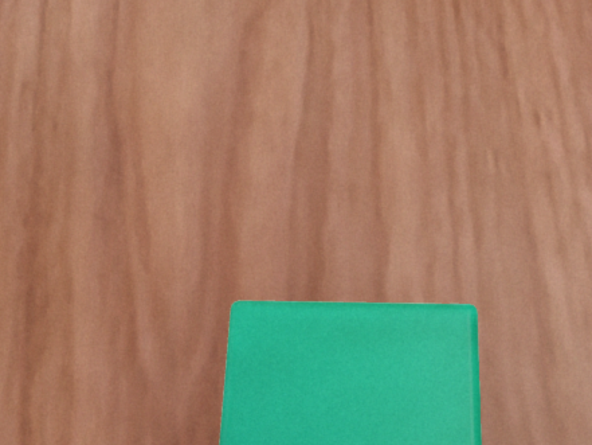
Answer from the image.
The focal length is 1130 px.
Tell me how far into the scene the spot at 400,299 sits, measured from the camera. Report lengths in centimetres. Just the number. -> 19.8
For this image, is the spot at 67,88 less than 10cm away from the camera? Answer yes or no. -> no
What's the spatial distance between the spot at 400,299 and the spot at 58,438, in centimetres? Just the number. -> 6.2
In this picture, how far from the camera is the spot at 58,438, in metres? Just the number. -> 0.190
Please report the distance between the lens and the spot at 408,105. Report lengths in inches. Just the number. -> 8.6
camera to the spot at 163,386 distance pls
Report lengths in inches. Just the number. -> 7.6
